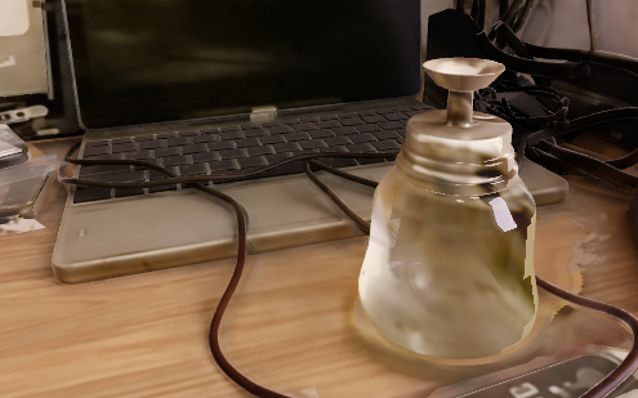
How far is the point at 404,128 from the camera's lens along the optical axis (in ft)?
1.36

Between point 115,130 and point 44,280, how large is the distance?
0.19m

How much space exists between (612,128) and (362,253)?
0.22m

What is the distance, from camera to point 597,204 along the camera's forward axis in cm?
32.3

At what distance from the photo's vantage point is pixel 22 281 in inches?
10.15

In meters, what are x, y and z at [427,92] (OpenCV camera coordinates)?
(0.092, -0.091, 0.474)

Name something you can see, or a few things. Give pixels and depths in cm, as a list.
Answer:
- glass pump bottle [483,263]: 18.7 cm

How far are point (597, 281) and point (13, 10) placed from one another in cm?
43.3

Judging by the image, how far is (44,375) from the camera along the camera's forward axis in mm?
202

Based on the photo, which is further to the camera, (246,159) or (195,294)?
(246,159)

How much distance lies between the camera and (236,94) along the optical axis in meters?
0.43

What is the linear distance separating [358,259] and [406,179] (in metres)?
0.09

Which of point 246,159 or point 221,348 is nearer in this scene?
point 221,348

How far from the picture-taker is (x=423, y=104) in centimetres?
46.8

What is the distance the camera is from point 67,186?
358 millimetres

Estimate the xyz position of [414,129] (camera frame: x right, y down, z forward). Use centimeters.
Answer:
(3.3, -2.4, 18.9)

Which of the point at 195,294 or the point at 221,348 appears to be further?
the point at 195,294

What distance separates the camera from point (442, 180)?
0.603 feet
